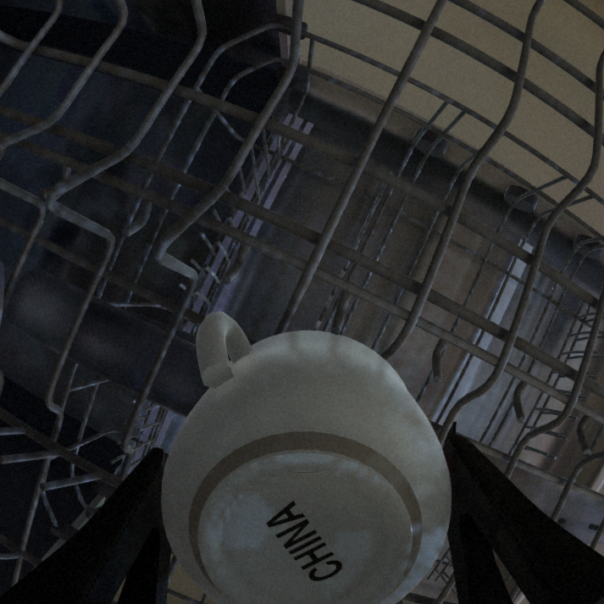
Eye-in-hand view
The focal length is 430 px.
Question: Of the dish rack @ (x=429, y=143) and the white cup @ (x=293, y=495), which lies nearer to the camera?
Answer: the white cup

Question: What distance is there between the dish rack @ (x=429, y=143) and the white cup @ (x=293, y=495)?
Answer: 401 mm

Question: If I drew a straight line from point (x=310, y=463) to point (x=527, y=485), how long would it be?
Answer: 217 mm

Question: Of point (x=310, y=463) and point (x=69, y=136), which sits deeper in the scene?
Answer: point (x=69, y=136)

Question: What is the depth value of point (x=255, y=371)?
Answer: 88 mm

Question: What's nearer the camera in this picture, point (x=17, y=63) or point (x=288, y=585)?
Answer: point (x=288, y=585)

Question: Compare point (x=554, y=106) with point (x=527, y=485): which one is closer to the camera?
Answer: point (x=554, y=106)

